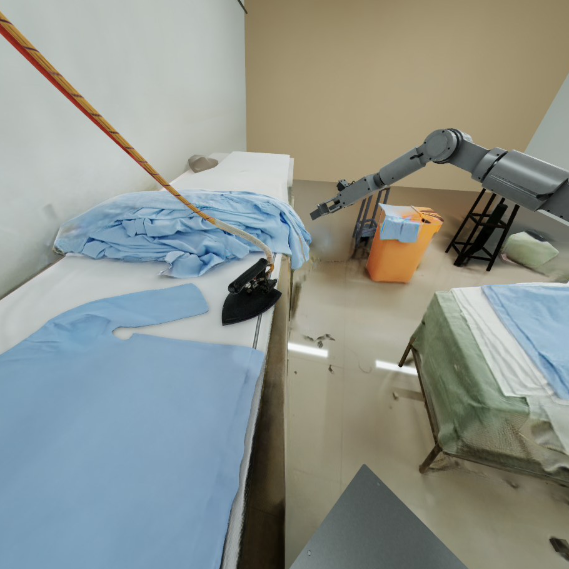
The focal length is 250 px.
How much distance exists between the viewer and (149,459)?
0.419 metres

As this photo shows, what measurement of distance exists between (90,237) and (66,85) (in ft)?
1.843

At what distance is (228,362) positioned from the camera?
57.7 centimetres

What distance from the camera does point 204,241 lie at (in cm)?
85.9

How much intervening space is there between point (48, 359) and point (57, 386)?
87 mm

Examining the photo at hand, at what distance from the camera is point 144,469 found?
408 mm

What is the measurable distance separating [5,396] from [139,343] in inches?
9.49

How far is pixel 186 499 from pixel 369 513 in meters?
0.626

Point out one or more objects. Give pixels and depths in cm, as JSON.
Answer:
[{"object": "black iron", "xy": [254, 300], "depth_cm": 72.4}, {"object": "orange bin", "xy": [403, 234], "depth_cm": 202.1}]

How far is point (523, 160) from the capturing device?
450 mm

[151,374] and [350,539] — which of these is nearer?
[151,374]

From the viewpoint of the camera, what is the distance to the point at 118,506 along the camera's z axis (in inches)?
14.56

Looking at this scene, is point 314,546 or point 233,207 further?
point 233,207

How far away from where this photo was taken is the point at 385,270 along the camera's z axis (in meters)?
2.333

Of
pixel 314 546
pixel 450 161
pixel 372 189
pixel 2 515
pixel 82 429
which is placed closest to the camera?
pixel 2 515

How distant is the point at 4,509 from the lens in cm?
35.3

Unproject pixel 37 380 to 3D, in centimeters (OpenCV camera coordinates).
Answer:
(-51.3, 19.3, 50.2)

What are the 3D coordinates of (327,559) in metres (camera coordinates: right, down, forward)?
(0.100, 0.693, 0.678)
